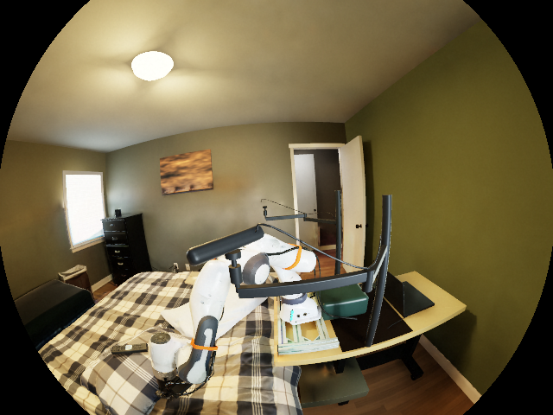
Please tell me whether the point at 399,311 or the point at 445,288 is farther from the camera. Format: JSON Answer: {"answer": "point at 445,288"}
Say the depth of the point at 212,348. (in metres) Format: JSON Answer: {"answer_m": 0.428}
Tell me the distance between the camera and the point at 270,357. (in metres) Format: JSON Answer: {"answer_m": 0.763}
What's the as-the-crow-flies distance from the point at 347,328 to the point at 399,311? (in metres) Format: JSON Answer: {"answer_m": 0.319}
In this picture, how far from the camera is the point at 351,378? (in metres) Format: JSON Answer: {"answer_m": 0.834}
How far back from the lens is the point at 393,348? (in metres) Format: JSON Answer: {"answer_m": 1.056}
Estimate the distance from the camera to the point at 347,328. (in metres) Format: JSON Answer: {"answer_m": 0.802}
